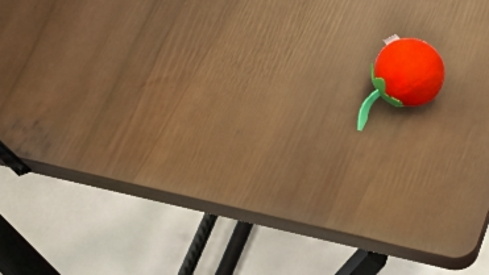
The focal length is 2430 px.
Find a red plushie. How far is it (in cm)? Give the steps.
Position in the image: (414, 74)
Opposite edges: (371, 80), (434, 95)
Apparent span = √((434 - 371)² + (95 - 80)²) = 65 px
Physical span ≈ 4.8 cm
Depth = focal length × physical span / apparent span = 2430 × 4.8 / 65 = 179.4 cm
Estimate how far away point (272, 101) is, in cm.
183.7
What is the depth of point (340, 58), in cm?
186.3
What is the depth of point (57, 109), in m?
1.852
